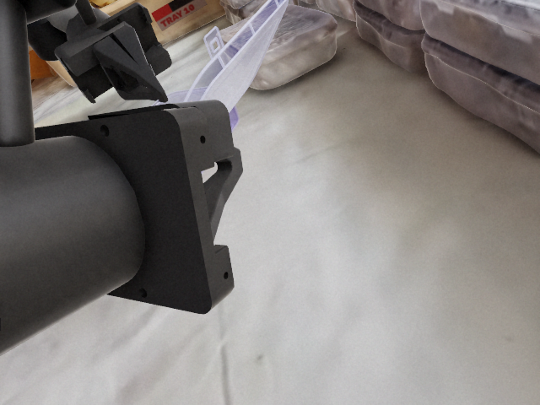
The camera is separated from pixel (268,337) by 18 centimetres.
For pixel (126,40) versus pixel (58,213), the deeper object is pixel (126,40).
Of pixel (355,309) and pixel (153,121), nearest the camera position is pixel (153,121).
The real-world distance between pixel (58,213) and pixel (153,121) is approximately 4 centimetres.
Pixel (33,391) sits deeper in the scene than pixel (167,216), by 9 centimetres.
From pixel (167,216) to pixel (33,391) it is 17 centimetres.
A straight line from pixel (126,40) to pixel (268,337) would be 32 centimetres long.
